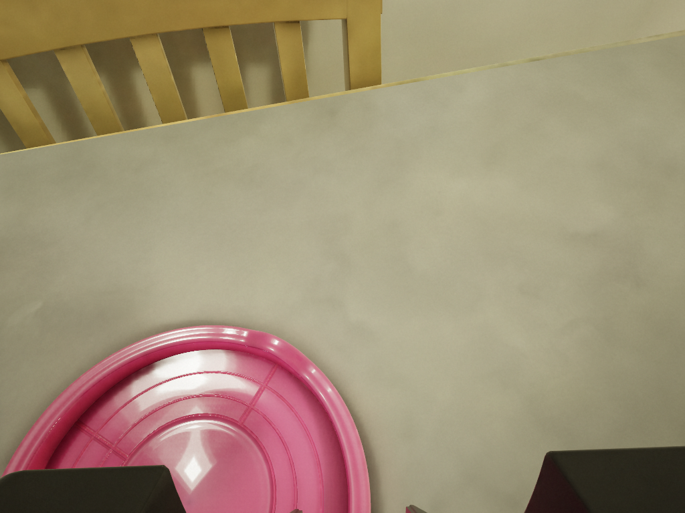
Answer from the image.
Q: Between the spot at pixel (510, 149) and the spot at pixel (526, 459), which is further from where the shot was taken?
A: The spot at pixel (510, 149)
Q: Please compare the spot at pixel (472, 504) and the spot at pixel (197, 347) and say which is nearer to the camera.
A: The spot at pixel (472, 504)
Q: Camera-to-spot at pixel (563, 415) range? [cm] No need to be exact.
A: 23 centimetres
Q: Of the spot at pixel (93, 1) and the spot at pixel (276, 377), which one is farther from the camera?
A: The spot at pixel (93, 1)
